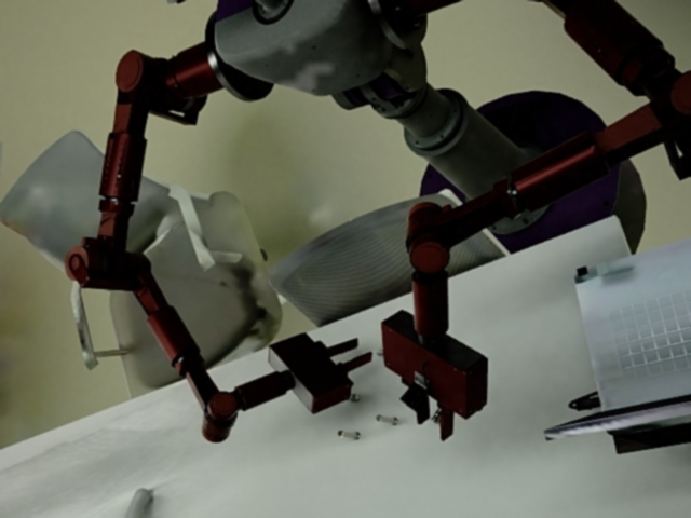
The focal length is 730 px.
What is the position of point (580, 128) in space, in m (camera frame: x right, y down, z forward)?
(0.595, -0.330, 1.858)

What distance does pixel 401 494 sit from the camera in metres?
1.385

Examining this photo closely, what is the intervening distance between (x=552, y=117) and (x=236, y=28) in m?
1.005

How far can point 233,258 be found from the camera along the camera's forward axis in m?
2.180

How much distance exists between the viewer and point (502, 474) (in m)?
1.284

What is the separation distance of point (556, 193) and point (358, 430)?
76.3 centimetres

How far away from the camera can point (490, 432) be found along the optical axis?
4.323ft

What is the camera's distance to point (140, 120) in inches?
55.19

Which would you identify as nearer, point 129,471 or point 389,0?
point 389,0

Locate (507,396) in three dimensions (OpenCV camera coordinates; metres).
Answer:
(0.292, 0.247, 1.318)

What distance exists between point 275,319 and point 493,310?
0.861 metres

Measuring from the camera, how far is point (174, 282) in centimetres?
235.9

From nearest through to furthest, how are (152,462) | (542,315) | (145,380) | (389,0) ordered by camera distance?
1. (389,0)
2. (542,315)
3. (152,462)
4. (145,380)

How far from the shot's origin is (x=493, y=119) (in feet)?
6.456

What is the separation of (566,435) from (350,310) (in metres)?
0.800

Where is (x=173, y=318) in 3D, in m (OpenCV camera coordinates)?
(-0.324, 0.113, 1.380)

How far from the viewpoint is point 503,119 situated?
1950 mm

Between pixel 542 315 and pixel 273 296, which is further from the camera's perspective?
pixel 273 296

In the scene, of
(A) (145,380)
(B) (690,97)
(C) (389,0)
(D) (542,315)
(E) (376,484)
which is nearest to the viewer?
(B) (690,97)

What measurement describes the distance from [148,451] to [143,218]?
31.57 inches

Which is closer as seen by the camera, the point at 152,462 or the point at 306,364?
the point at 306,364

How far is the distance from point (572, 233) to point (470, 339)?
10.71 inches

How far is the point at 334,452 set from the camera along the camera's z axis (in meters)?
1.497
